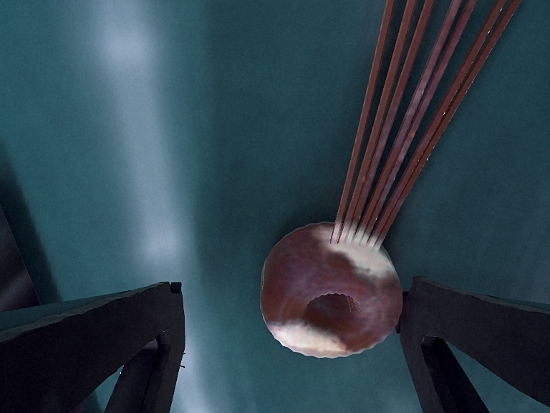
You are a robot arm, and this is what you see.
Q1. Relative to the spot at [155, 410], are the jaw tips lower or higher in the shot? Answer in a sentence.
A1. The jaw tips are higher in the shot.

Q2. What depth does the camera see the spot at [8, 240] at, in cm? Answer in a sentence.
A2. The z-distance from the camera to the spot at [8, 240] is 8.3 cm.

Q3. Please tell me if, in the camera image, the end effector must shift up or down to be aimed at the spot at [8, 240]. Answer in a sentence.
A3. In this camera frame, the fingers aim at the spot at [8, 240] once they move up.

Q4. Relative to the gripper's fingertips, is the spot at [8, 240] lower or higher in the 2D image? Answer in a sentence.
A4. In the 2D image, the spot at [8, 240] appears higher than the gripper's fingertips.

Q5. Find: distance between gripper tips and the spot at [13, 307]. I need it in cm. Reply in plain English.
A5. Straight-line range from the fingertips to the spot at [13, 307]: 7.2 cm.

